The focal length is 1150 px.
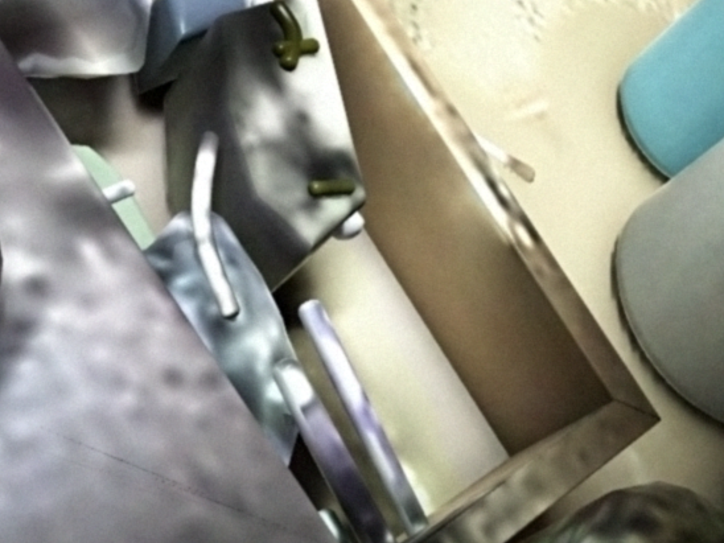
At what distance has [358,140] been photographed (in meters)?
0.211

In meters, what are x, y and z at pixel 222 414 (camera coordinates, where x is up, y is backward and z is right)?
(-0.016, -0.127, -0.016)

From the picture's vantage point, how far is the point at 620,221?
0.877ft

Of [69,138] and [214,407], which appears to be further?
[69,138]

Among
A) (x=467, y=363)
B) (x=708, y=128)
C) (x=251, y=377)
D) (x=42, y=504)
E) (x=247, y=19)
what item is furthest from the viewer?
(x=708, y=128)

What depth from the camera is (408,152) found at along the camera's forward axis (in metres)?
0.203

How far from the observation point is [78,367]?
12.2 cm

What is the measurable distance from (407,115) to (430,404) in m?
0.052

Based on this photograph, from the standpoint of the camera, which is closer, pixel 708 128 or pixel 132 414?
pixel 132 414

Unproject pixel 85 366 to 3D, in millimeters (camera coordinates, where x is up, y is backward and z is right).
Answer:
(-10, -123, -30)

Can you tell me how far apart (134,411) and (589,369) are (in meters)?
0.092

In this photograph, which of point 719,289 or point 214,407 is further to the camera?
point 719,289

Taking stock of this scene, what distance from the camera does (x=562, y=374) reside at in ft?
0.639

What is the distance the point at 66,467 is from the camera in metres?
0.116

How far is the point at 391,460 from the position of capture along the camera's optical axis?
176mm

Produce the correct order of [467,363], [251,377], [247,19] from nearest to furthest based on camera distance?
[251,377]
[247,19]
[467,363]

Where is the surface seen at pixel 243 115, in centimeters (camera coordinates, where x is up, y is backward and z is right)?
(2.4, -17.7, -1.8)

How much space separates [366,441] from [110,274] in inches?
2.36

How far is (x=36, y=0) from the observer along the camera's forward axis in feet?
0.596

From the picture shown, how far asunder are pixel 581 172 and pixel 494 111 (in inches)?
1.00

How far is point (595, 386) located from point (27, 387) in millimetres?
103

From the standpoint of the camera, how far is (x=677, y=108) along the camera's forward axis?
0.882ft

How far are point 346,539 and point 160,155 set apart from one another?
0.251 ft
